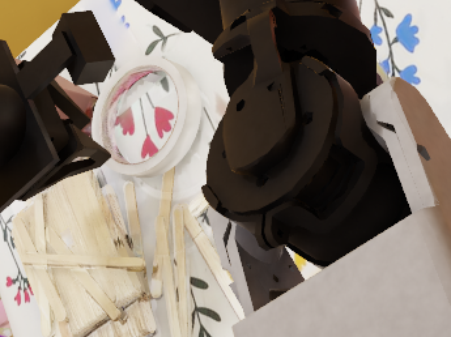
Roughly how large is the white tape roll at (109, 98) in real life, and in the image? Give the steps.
Real size ≈ 9.6 cm
Opposite edges: (127, 174), (166, 59)
Size in the image = √((166 − 127)² + (174 − 59)²) = 121 px
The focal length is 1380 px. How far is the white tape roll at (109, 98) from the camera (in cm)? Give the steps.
Depth = focal length × real size / size in the image = 1380 × 9.6 / 121 = 109.5 cm
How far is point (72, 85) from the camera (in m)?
1.15
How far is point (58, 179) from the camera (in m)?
0.98
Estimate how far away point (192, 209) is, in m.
1.05
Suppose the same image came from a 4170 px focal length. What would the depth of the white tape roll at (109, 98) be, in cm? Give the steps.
Depth = focal length × real size / size in the image = 4170 × 9.6 / 121 = 330.8 cm
